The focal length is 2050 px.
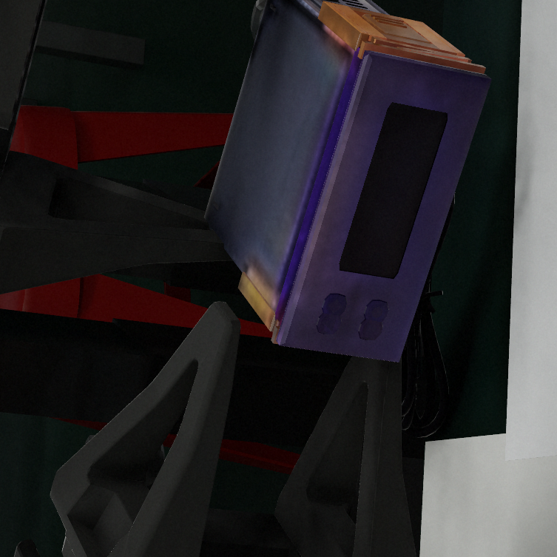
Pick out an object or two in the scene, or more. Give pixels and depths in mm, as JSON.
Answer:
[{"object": "box", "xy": [347, 205], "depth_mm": 491}]

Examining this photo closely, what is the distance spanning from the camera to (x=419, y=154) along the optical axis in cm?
49.3

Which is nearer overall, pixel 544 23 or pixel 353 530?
pixel 353 530

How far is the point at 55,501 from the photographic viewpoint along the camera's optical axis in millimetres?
556

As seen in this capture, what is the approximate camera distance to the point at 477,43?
26.73 inches

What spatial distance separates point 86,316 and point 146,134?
21.3 cm

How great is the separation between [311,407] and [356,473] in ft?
2.436

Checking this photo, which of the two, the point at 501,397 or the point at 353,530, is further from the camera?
the point at 501,397

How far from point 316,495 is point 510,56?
0.553 ft

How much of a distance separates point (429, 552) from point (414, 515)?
990 millimetres

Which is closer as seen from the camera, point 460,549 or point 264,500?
point 460,549

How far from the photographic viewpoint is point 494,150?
2.168ft

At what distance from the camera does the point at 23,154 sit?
587 mm

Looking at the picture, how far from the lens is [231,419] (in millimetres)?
1298

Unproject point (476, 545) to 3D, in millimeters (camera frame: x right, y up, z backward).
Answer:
(62, -83, -639)

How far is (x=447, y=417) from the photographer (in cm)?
66.7

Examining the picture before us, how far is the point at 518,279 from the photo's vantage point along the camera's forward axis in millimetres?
636

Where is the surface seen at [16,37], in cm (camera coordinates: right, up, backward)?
(-6.5, 6.0, -51.0)
